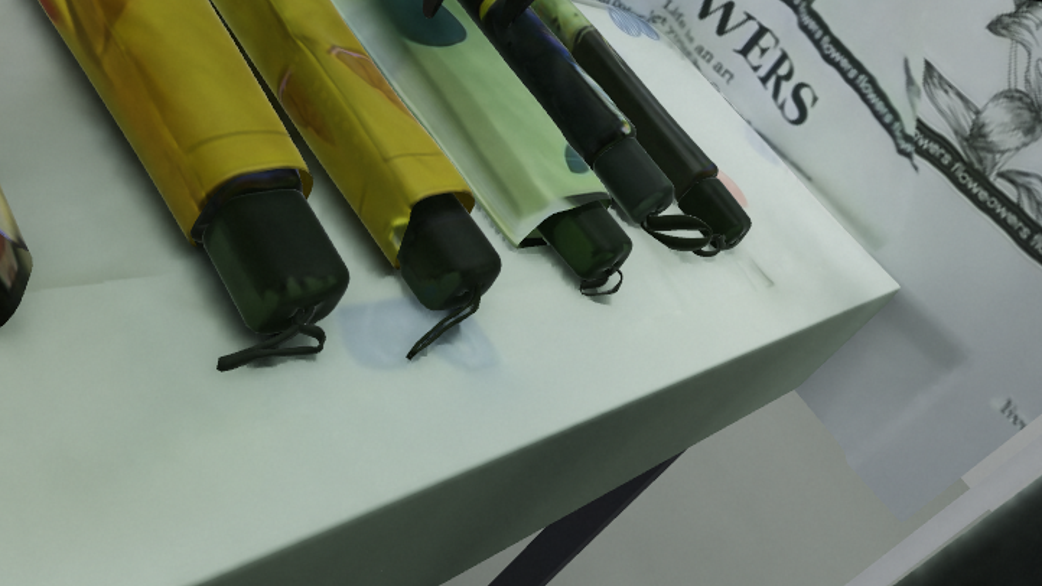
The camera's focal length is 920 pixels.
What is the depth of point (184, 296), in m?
0.336
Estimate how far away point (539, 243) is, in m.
0.512
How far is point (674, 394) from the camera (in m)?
0.515
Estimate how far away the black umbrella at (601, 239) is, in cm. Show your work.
Actual span ≈ 3.7 cm
Opposite edges: (567, 264), (621, 226)
Span in pixels = √((621 - 567)² + (264 - 226)²) = 66 px
Depth = focal length · actual span / span in pixels = 920 · 3.7 / 66 = 51.6 cm
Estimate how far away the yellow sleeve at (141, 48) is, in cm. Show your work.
Actual span ≈ 5.7 cm
Opposite edges: (90, 80), (210, 5)
Span in pixels = √((210 - 90)² + (80 - 5)²) = 142 px
Depth = focal length · actual span / span in pixels = 920 · 5.7 / 142 = 36.9 cm
